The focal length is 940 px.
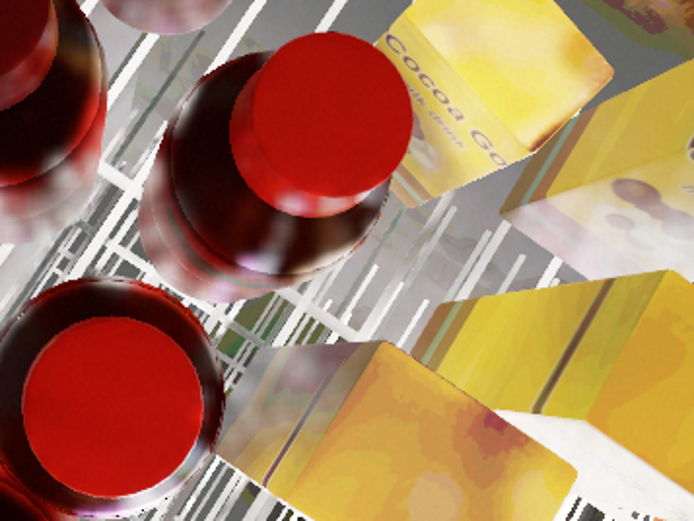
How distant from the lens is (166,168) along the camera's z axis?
195 mm

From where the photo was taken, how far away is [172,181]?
0.631 feet

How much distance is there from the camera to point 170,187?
0.637 feet

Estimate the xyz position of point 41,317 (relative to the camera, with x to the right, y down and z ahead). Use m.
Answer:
(-0.058, 0.011, 0.171)

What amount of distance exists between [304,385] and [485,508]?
49 mm

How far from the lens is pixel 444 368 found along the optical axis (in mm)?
266

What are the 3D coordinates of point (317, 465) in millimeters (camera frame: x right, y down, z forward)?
(-5, 37, 169)

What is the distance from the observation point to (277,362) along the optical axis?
24.9 centimetres

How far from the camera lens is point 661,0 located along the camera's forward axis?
0.279 m

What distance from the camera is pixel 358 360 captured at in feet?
0.592

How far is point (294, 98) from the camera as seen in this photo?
15.9 centimetres

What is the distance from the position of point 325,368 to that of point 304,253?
0.027 metres

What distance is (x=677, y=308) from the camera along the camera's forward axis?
0.193 metres

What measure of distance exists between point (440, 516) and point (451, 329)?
0.360ft

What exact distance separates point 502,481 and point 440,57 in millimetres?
101

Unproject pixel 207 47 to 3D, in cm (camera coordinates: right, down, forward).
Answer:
(-7.4, -11.0, 48.7)
